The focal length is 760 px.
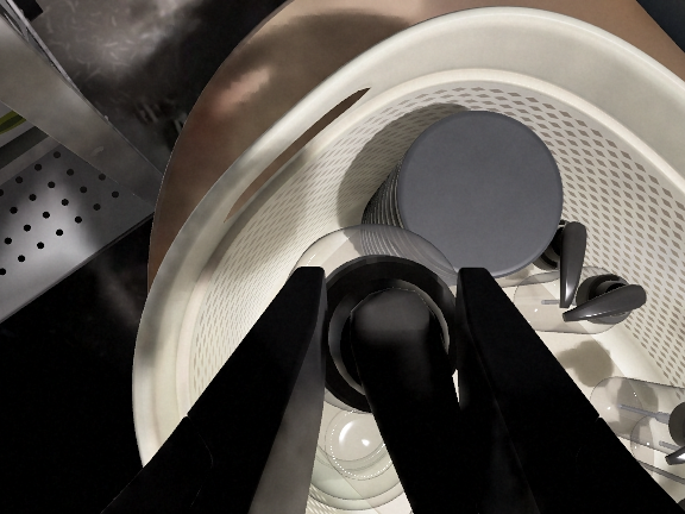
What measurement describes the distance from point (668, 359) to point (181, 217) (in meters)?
0.333

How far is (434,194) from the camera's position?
0.341m

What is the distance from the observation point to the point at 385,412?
106 mm

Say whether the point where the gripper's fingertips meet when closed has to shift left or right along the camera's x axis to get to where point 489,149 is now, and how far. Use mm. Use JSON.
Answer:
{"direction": "right", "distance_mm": 61}

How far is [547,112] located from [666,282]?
13.5 cm

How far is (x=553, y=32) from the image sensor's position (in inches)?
12.61

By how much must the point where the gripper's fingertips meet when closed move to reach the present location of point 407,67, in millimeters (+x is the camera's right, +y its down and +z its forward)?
(23, -89, 219)

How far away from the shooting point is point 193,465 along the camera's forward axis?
79 mm

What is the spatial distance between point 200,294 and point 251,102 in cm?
21.7

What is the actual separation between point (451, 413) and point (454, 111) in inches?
12.01

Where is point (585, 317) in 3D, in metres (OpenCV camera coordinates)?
(0.122, 0.030, 0.378)

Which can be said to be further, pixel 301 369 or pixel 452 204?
pixel 452 204

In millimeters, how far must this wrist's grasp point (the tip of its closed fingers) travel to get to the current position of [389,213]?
255

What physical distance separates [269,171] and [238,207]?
0.104 ft

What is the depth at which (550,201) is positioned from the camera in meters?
0.345

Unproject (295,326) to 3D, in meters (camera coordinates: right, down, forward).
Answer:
(-0.006, 0.009, 0.100)

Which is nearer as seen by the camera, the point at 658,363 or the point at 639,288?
the point at 639,288

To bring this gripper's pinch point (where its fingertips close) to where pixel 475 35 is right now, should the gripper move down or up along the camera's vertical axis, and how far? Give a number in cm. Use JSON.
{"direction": "up", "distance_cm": 10.0}

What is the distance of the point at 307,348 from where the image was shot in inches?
3.81

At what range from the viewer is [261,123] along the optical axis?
518 mm

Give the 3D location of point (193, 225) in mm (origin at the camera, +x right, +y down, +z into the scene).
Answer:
(-57, -12, 296)

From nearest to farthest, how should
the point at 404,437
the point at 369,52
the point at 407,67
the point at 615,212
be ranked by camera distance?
the point at 404,437 < the point at 369,52 < the point at 407,67 < the point at 615,212

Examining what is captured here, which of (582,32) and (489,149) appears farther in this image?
(489,149)

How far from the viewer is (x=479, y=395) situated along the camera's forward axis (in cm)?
9.6

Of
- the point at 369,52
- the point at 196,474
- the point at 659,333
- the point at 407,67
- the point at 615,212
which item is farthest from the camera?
the point at 659,333

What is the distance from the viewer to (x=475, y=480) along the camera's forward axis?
0.104m
